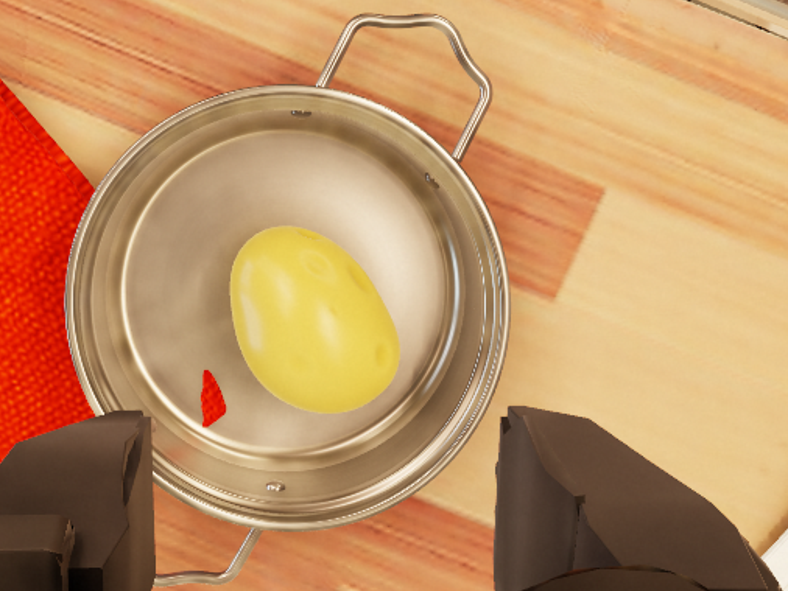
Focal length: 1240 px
- For alignment with the potato, what lateral step should the arm take?
- 0.2 inches to the right.
- Estimate how far the spot at 161,134 sits to the left or right of the gripper tips.
- 1.2 inches to the left.
- if the hand moves 10 inches straight ahead, does it still fall short of the spot at 430,431
Return a boolean.
- False
- Would a 2 inches advance of the TCP along its approach vector fall short of the potato? Return a boolean.
- True
